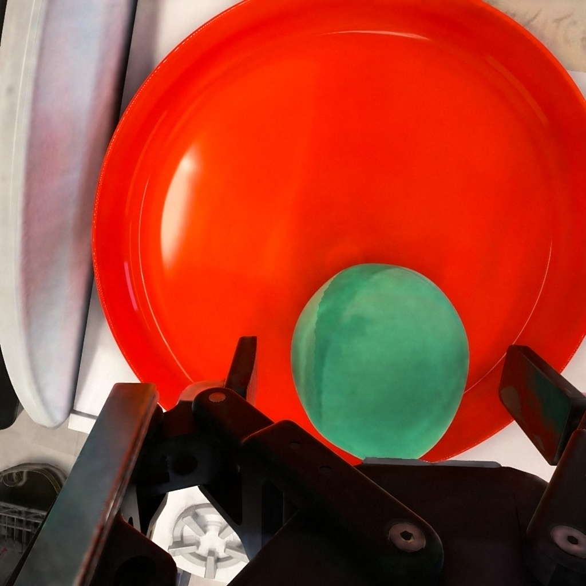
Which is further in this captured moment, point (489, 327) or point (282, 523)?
point (489, 327)

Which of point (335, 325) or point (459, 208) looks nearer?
point (335, 325)

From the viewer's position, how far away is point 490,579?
0.225ft

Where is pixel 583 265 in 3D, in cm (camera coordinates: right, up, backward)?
(10.7, 1.0, -16.2)

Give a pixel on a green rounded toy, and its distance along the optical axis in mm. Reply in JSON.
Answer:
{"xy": [350, 364], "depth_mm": 129}

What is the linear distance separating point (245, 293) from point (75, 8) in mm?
105

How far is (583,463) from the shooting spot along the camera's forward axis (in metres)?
0.085

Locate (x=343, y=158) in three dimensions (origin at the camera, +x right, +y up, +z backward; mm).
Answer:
(18, 49, -161)

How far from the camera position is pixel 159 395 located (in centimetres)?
17.8

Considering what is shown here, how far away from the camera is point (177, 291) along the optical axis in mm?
180

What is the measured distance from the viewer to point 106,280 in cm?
16.3

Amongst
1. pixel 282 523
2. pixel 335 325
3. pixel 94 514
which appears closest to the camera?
pixel 94 514

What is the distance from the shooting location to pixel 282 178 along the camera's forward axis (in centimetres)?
16.4

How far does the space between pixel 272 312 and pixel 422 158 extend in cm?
8.2

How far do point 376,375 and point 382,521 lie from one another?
0.193ft

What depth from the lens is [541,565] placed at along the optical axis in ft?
0.220

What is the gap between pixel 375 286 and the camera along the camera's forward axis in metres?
0.137

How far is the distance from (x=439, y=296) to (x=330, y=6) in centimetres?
9.8
